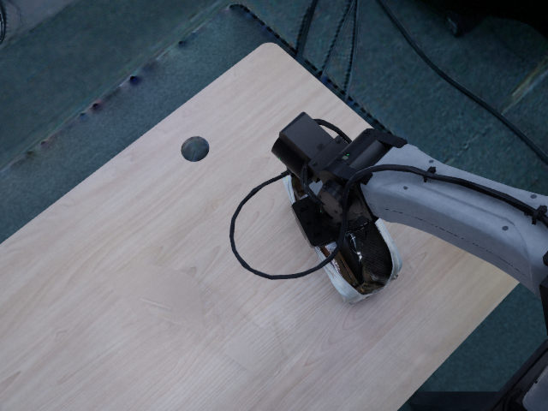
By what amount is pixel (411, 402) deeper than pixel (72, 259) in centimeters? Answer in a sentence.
Pixel (411, 402) is farther by 44.6cm.
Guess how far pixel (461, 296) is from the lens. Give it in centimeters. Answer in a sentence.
It's about 72.2cm away.
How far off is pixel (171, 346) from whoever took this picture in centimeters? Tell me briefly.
About 71.8cm from the camera.
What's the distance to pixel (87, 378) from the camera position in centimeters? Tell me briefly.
Around 70.8cm.
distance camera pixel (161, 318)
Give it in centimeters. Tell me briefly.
Approximately 73.3cm.
